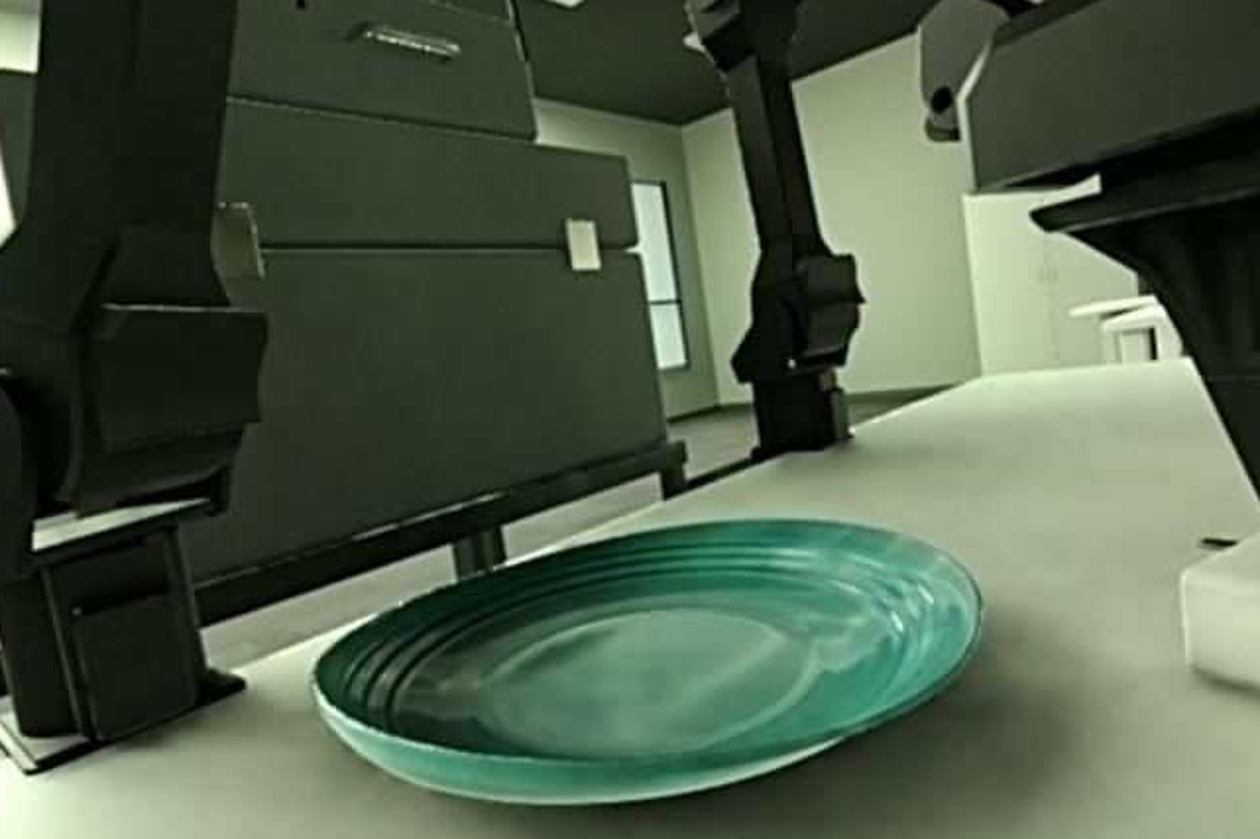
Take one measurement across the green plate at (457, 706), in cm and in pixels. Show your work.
Real span: about 16.0 cm
Edges: (338, 733), (978, 591)
Span in the image = sqrt((978 - 338)^2 + (733 - 591)^2) = 656 px
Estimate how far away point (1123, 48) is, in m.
0.11
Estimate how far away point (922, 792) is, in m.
0.15
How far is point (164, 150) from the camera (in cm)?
22.8
